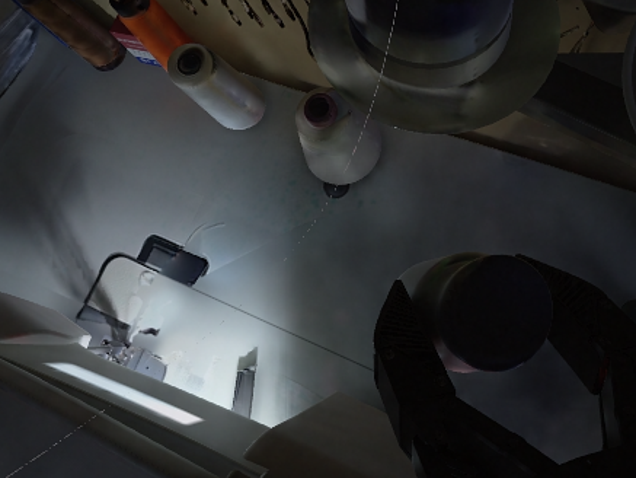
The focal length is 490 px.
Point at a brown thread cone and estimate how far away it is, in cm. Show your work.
Position in the image: (73, 18)
Endpoints: (52, 32), (76, 3)
Span in the image = sqrt((76 - 52)^2 + (32 - 3)^2) = 38 px
Physical span: about 3.9 cm
Depth = focal length * physical span / span in the image = 490 * 3.9 / 38 = 50.3 cm
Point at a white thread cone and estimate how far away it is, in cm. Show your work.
Position in the image: (230, 93)
Endpoints: (173, 51), (257, 120)
Span in the image = sqrt((257 - 173)^2 + (120 - 51)^2) = 109 px
Physical span: about 10.7 cm
Depth = focal length * physical span / span in the image = 490 * 10.7 / 109 = 48.1 cm
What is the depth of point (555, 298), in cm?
23.7
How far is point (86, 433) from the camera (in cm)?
24.0
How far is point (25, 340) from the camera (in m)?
0.321
